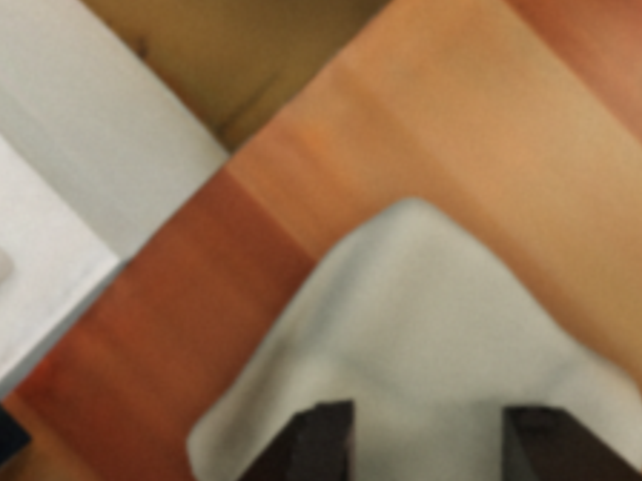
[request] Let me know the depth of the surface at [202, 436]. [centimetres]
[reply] Relative to the camera, the surface at [202, 436] sits at a depth of 10 cm.
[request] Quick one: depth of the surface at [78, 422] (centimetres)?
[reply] Measured from the camera, the surface at [78, 422] is 11 cm away.
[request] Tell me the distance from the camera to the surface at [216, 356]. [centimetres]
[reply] The estimated depth of the surface at [216, 356] from the camera is 10 cm.
